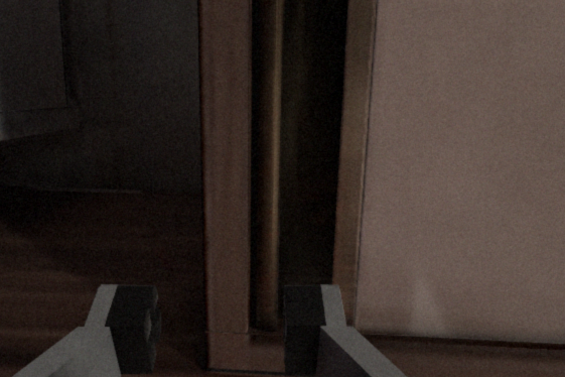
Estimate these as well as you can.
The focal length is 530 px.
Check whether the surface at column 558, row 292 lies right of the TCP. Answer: Yep
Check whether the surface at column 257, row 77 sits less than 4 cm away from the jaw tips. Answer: Nope
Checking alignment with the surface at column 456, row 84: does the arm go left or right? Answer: right
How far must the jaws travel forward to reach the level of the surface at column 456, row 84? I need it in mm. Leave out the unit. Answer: 58
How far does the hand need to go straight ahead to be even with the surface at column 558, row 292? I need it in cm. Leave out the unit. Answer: 3
